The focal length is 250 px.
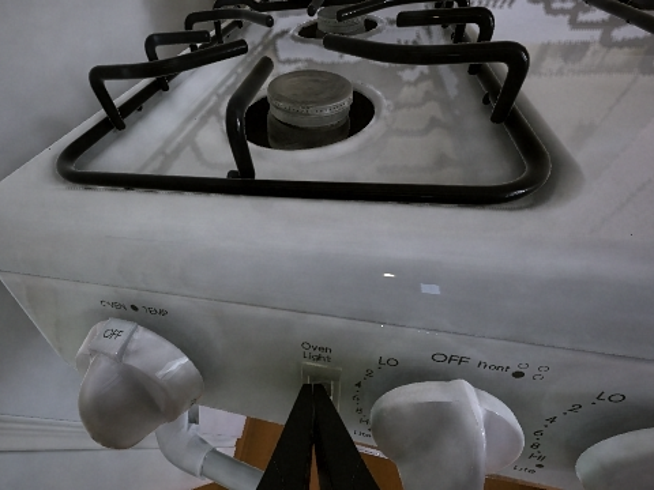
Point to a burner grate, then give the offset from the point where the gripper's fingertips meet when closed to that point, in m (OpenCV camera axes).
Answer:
[478, 56], offset (0.066, -0.137, -0.004)

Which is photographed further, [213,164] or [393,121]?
[393,121]

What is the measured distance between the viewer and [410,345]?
0.313 ft

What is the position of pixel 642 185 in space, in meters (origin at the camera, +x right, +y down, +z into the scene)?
(0.100, -0.019, 0.093)

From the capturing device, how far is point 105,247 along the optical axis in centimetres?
9.4

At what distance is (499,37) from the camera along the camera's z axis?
7.53 inches

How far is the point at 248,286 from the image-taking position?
0.092 m

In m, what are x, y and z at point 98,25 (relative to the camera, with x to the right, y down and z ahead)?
(-0.230, -0.220, 0.231)

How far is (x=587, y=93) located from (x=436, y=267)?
0.130m

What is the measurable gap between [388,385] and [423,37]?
327mm

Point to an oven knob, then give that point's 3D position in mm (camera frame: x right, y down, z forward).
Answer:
[153,374], at (-70, 52, 95)

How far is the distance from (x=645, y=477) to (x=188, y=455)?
22.1cm

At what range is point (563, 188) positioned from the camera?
9.6 centimetres

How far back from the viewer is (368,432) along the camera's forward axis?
0.129 m

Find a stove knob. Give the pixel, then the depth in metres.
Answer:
(450, 414), 0.084 metres

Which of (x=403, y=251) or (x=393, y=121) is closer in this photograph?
(x=403, y=251)

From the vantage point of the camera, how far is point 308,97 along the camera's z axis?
0.169m

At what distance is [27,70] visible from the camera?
0.592ft

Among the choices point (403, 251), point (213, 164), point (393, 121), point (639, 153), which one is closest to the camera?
point (403, 251)
